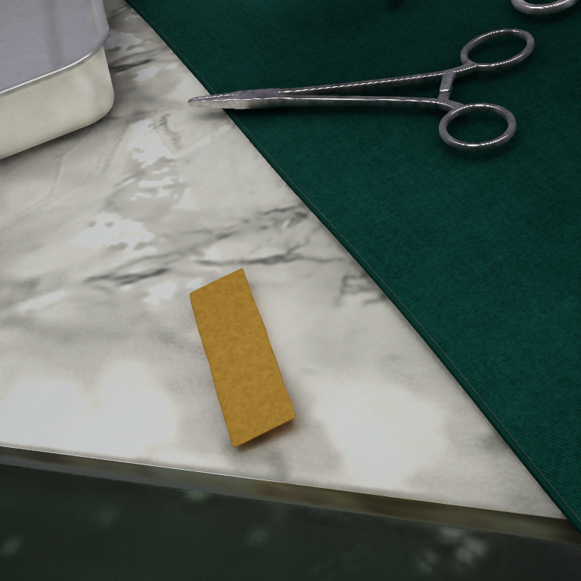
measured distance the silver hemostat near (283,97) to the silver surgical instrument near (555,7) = 10.3 centimetres
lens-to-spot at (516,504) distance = 23.8 centimetres
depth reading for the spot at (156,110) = 40.5 centimetres
